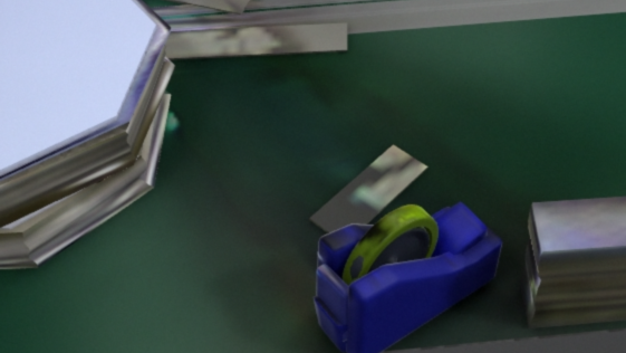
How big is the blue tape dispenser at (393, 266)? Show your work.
Physical size ≈ 17.6 cm
Opposite edges: (317, 317), (474, 214)
Apparent size = √((474 − 317)² + (317 − 214)²) = 188 px
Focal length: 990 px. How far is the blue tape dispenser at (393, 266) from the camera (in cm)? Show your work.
Distance = focal length × physical size / apparent size = 990 × 17.6 / 188 = 92.7 cm
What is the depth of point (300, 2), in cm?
128.3
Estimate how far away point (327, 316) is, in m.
0.894
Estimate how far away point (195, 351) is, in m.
0.932
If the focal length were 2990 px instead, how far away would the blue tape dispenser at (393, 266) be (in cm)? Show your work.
Distance = focal length × physical size / apparent size = 2990 × 17.6 / 188 = 279.9 cm
